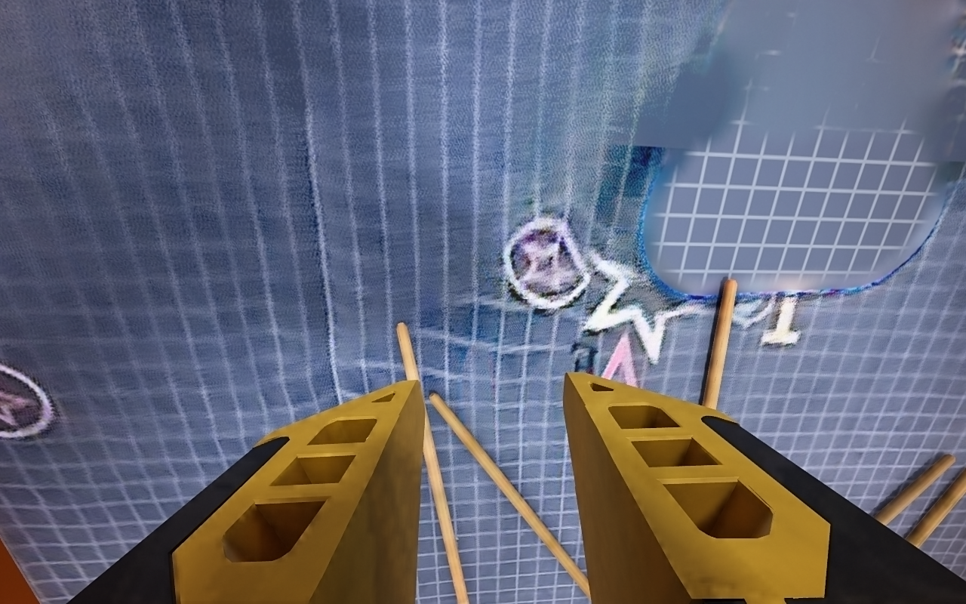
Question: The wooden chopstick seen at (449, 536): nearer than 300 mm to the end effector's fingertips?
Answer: yes

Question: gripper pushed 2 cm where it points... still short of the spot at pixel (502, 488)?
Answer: yes

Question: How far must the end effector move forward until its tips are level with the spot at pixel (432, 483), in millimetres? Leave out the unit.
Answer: 38

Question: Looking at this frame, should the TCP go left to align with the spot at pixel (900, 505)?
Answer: no

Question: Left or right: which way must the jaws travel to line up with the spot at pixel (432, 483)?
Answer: left

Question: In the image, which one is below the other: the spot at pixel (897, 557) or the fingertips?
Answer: the spot at pixel (897, 557)

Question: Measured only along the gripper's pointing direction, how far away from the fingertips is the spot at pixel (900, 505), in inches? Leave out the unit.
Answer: 2.1

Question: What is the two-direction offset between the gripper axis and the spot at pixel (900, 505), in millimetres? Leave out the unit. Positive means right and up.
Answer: 277, -165

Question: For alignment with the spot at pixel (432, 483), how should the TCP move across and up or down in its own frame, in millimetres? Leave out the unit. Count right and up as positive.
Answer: -31, -113

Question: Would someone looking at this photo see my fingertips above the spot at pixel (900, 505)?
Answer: yes

